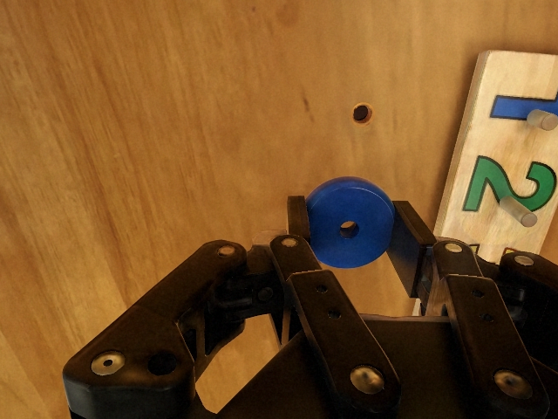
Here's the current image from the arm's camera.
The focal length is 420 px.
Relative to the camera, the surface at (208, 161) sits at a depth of 0.206 m.
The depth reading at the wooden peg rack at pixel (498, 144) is 0.191 m.
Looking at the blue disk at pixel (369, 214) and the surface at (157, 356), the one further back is the blue disk at pixel (369, 214).
